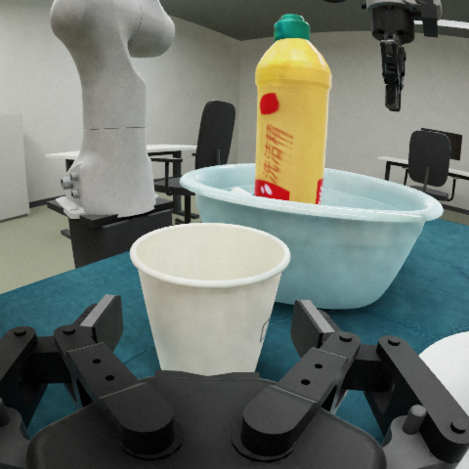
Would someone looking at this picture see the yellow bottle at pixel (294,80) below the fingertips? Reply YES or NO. NO.
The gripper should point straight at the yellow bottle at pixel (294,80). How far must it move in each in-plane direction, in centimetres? 6.2 centimetres right; 13.9 centimetres up.
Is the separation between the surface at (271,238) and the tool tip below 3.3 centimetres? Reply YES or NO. NO.
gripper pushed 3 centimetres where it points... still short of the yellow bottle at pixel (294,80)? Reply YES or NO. YES.
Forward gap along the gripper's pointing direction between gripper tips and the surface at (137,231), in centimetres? Approx. 34.8 centimetres.
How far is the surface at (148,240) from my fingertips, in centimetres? Approx. 4.7 centimetres.
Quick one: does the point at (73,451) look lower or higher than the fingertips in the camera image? Lower.
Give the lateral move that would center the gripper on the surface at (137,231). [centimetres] 11.7 centimetres left.
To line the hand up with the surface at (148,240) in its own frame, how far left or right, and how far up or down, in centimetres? 3.0 centimetres left; 3.5 centimetres up.
